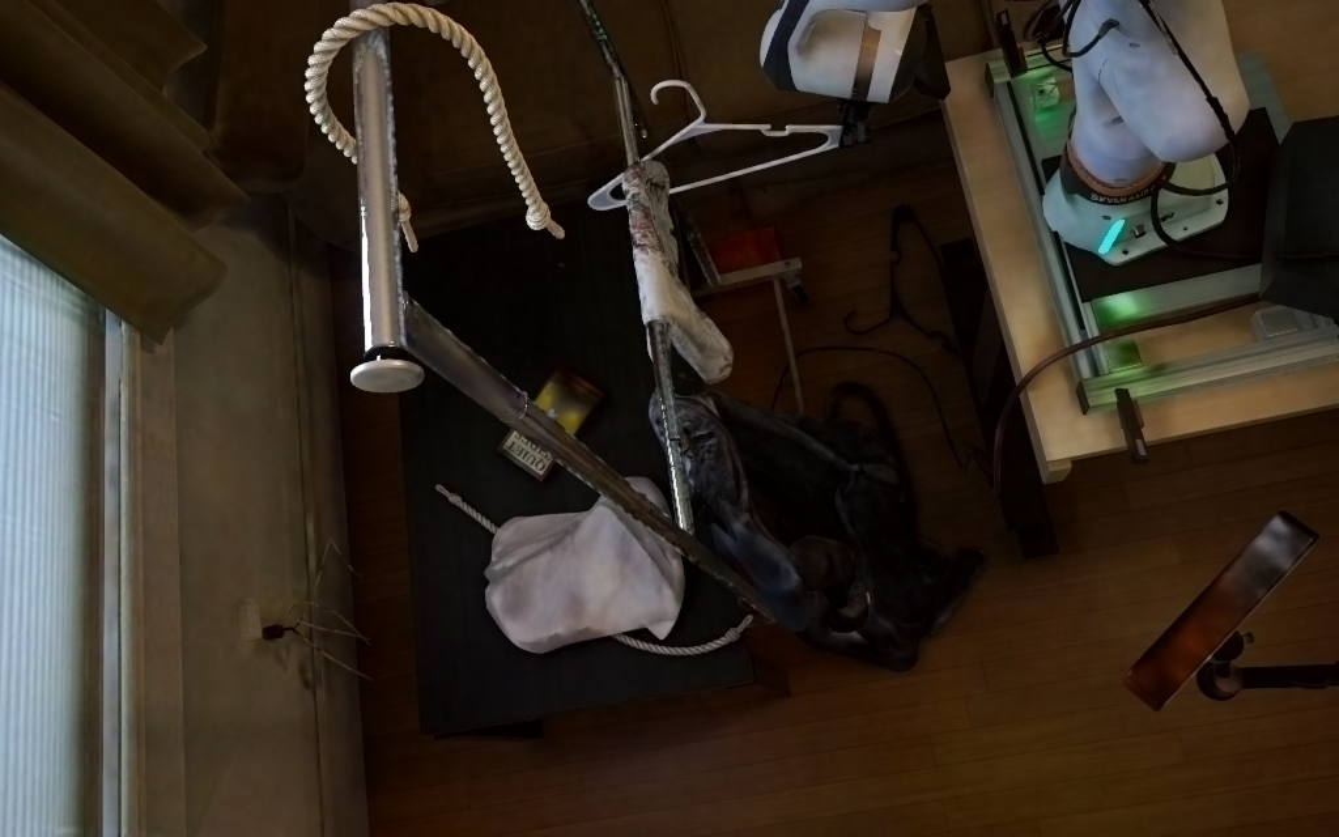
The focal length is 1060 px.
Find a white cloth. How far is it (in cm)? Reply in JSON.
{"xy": [581, 559], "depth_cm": 169.6}
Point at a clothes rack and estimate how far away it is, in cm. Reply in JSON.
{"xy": [385, 365], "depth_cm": 55.7}
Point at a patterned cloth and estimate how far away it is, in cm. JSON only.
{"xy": [645, 221], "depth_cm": 144.2}
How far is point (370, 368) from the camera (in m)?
0.557
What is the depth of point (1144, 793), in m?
1.880
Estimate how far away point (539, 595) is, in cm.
169.2
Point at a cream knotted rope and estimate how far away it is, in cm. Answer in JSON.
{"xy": [318, 98], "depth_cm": 66.2}
